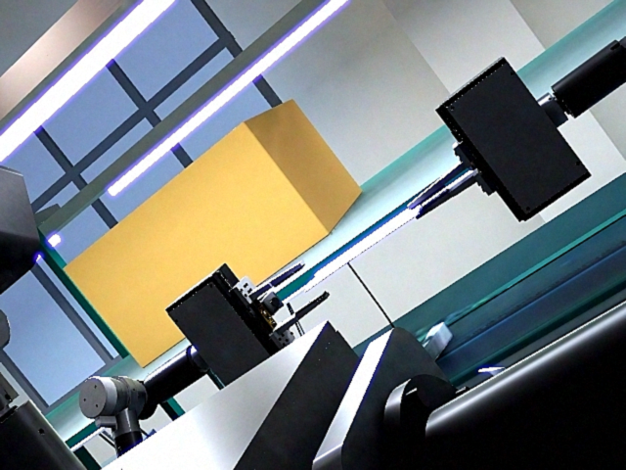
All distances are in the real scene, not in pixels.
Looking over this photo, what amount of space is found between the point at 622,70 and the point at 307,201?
787 mm

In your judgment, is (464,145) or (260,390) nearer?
(260,390)

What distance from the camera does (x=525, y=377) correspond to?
35.2 cm

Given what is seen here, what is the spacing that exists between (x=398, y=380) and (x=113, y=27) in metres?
0.83

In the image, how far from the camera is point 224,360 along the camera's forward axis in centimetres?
102.3

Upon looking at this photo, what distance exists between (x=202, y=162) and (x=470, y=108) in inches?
30.96

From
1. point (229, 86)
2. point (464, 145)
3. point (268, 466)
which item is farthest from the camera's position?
point (229, 86)

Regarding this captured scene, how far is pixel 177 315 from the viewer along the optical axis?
1022 mm

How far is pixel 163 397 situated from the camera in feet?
3.51

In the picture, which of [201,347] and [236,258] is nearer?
[201,347]

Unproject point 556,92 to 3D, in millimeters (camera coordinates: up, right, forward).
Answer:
(151, 257, 894)

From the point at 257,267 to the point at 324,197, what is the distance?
0.19m

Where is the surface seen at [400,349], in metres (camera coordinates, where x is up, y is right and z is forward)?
(-0.058, 0.044, 0.427)

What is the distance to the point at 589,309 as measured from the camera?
1671 millimetres

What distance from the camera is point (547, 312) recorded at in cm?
178.3

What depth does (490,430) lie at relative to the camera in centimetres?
34.6

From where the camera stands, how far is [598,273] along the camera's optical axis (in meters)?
1.78

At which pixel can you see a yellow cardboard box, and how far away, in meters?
(272, 188), 1.553 meters
